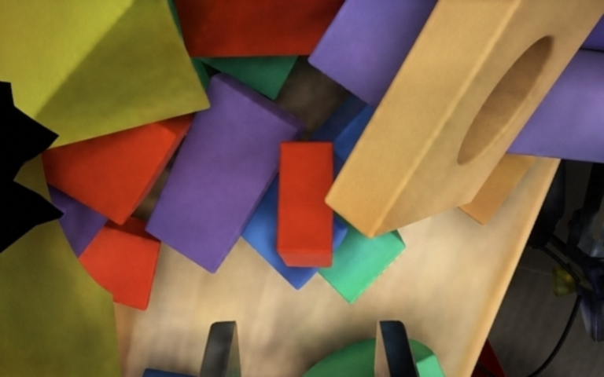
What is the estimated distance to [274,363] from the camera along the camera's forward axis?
28.1 centimetres

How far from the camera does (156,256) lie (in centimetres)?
23.9

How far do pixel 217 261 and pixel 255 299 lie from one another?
0.054 meters

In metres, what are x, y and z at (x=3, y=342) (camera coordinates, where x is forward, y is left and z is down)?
(0.122, 0.068, 0.035)

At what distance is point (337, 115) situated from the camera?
0.694 feet

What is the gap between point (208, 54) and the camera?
0.168 metres

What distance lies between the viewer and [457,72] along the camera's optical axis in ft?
0.355

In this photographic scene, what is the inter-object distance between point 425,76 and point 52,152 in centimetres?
12.1

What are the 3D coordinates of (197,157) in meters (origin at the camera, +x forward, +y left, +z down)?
(0.202, 0.039, -0.012)

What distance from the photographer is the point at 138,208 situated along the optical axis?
0.253 metres

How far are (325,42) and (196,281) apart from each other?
15.5 centimetres

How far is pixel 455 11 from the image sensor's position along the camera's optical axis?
108 millimetres

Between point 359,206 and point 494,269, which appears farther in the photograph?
point 494,269

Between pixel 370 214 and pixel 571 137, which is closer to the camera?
pixel 370 214

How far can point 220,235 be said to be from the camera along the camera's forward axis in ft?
0.708

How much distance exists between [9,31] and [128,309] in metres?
0.186

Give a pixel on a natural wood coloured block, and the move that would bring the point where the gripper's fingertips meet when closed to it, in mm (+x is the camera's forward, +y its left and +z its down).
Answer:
[491, 50], offset (-36, -36, -69)

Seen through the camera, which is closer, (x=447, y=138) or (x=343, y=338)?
(x=447, y=138)
